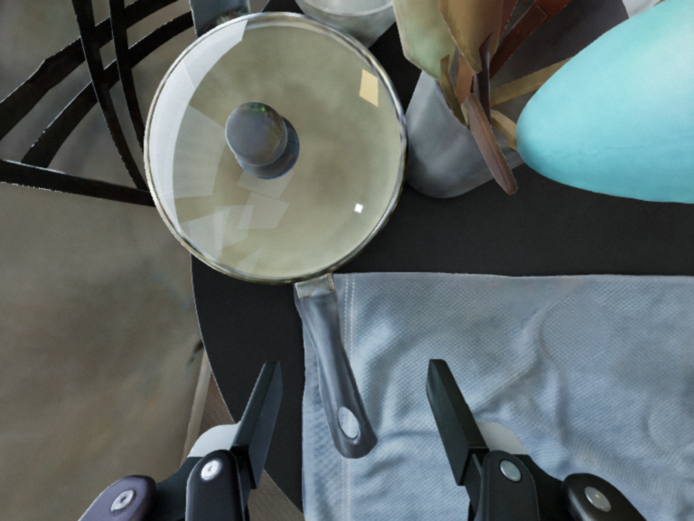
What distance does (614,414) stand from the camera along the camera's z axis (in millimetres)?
315

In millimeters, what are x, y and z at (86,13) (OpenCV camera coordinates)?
(-374, -354, 340)

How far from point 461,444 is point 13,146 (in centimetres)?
64.8

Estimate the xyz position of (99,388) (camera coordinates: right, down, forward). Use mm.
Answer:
(-611, 316, 586)

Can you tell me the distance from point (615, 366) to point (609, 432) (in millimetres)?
90

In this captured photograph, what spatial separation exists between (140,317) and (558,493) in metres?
0.870

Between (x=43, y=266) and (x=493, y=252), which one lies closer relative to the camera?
(x=493, y=252)

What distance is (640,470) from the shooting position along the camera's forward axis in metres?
0.317

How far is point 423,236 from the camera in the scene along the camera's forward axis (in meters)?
0.317

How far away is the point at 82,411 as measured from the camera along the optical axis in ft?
1.825

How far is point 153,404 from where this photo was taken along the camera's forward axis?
0.790 meters

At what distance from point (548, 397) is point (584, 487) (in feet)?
1.152

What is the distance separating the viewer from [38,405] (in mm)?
465

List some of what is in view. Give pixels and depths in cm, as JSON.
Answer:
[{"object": "frying pan", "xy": [333, 357], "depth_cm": 24.4}, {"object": "wooden utensil", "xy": [505, 175], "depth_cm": 11.2}]

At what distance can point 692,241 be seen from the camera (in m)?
0.307

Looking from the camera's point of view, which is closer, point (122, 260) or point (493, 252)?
point (493, 252)

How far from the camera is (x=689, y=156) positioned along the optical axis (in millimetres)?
66

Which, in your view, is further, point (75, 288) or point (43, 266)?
point (75, 288)
